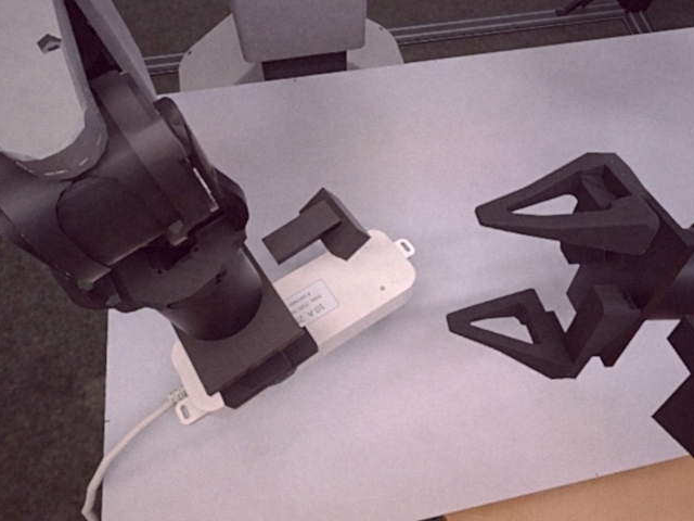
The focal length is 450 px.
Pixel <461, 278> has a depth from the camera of 0.450m.
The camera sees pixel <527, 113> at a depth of 0.546m.
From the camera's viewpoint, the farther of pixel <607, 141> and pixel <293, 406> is pixel <607, 141>.
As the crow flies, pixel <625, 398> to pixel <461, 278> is 0.180m.
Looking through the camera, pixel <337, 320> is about 0.361m away.
